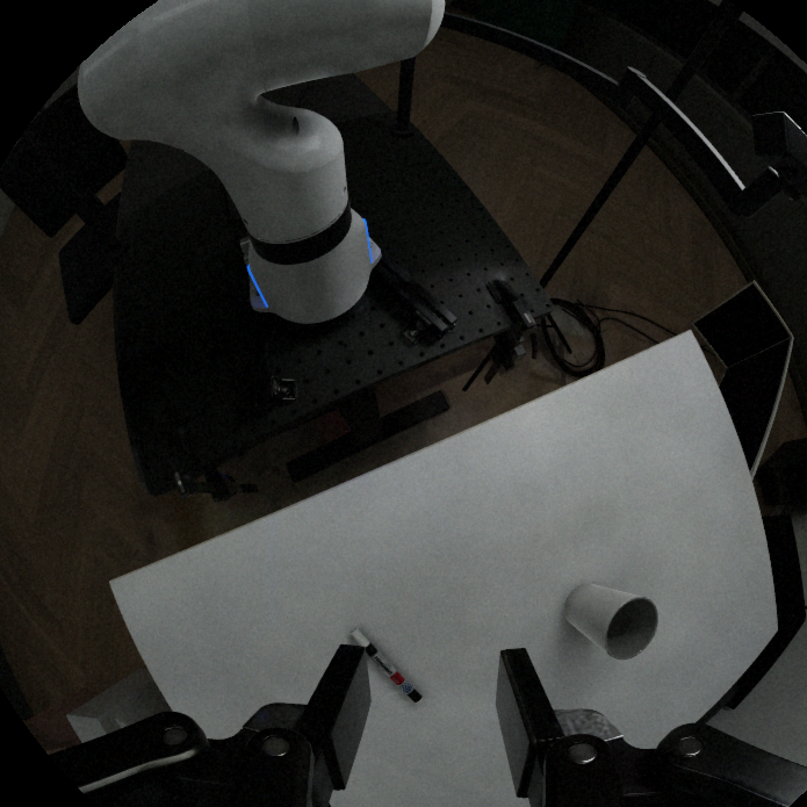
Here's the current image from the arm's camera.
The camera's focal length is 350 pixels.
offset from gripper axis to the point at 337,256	Left: 0.11 meters; up: 0.26 meters
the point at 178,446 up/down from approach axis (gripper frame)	Up: 0.06 meters
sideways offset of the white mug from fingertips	Right: 0.19 meters
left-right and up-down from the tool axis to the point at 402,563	Left: 0.05 meters; down: 0.09 meters
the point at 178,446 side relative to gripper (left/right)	Left
